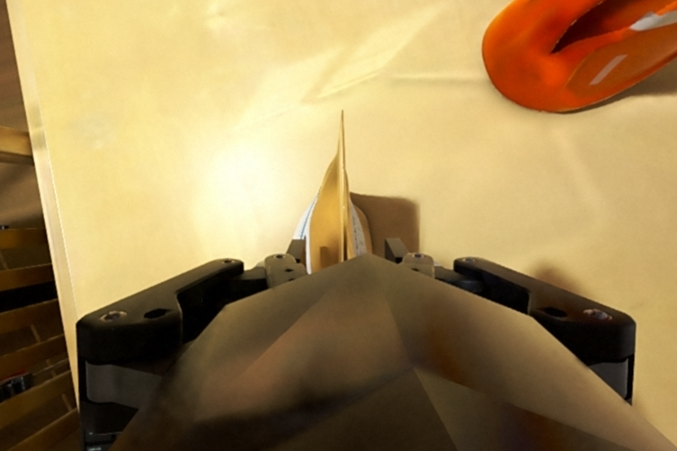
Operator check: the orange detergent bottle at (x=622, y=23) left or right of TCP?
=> The orange detergent bottle at (x=622, y=23)? right.
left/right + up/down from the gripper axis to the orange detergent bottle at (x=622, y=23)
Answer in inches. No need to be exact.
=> It's 9 in to the right and 6 in up in the gripper's frame.
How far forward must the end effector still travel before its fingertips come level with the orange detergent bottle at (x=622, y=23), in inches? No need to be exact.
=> 4 in along the approach axis.
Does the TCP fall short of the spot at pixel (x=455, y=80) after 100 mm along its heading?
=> yes
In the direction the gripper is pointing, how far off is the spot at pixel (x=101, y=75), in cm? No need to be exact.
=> It's 22 cm.
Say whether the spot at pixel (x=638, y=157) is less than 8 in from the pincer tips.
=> no
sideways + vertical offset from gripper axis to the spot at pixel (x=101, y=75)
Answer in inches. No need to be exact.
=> The in-plane displacement from the gripper axis to the spot at pixel (x=101, y=75) amounts to 11 in to the left and 6 in up.
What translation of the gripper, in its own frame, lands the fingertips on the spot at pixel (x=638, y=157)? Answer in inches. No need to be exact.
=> Using the gripper's own axes, the move from the fingertips to the spot at pixel (x=638, y=157) is 13 in to the right, 2 in up and 8 in forward.
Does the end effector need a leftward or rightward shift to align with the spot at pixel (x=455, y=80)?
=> Right for the spot at pixel (x=455, y=80).
